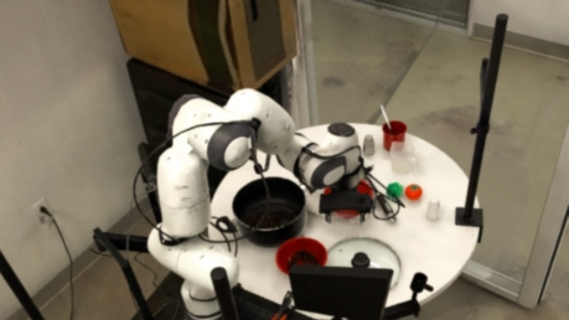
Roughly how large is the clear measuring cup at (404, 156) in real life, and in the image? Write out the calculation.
True size ≈ 10.8 cm
Endpoints: (404, 142), (404, 173)
Apparent size = 173 - 142 = 31 px
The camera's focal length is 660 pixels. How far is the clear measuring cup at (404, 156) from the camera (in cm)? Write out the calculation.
Depth = focal length · true size / apparent size = 660 · 10.8 / 31 = 229.9 cm
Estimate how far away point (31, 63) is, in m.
2.510
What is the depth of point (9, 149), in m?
2.592
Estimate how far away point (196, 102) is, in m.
1.382
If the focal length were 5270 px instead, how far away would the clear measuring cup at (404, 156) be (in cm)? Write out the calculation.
Depth = focal length · true size / apparent size = 5270 · 10.8 / 31 = 1836.0 cm
